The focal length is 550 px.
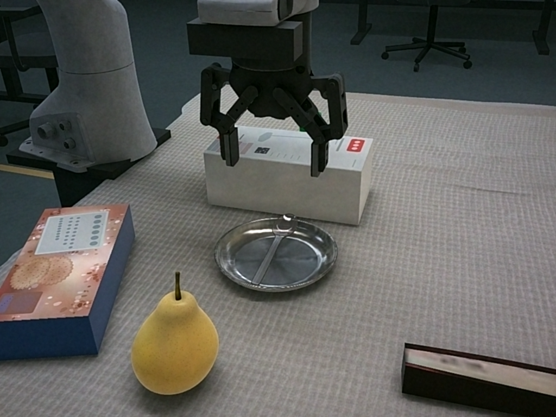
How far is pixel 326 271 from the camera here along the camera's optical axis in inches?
23.30

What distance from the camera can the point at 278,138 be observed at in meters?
0.752

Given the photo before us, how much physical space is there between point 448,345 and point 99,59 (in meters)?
0.600

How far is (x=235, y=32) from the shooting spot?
43.6cm

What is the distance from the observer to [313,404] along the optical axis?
1.520ft

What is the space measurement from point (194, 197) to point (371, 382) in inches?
15.49

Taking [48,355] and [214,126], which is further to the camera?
[214,126]

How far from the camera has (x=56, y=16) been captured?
0.752m

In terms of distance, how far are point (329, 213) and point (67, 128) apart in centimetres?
42.1

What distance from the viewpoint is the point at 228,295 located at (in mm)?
589

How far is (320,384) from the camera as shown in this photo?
482 millimetres

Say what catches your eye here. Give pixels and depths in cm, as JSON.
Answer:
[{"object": "yellow pear", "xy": [158, 365], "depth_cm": 43.5}, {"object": "clear spoon", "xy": [284, 226], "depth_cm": 67.8}]

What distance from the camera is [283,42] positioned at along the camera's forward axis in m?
0.428

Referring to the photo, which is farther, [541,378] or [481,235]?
[481,235]

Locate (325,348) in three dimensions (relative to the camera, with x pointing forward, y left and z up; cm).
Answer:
(51.9, -4.5, -13.1)

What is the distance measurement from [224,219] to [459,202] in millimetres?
317

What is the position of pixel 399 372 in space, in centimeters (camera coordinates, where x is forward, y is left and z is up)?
(49.1, -10.8, -14.6)

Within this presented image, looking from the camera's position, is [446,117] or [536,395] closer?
[536,395]
